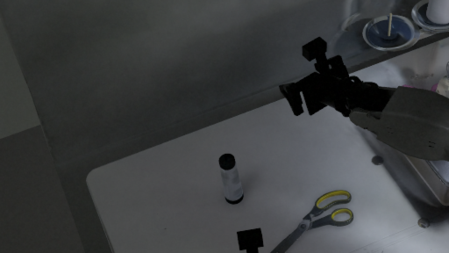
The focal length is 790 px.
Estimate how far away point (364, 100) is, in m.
1.401
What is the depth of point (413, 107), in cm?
136.9
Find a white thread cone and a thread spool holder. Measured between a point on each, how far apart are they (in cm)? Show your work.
White thread cone: pixel (235, 198), depth ≈ 176.7 cm
Thread spool holder: pixel (388, 27), depth ≈ 195.9 cm
Offset in the image plane ≈ 55.4 cm
Depth offset = 195.9 - 176.7 = 19.2 cm
Total distance = √(offset in the image plane² + depth offset²) = √(55.4² + 19.2²) = 58.6 cm
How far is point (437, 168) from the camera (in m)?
1.660
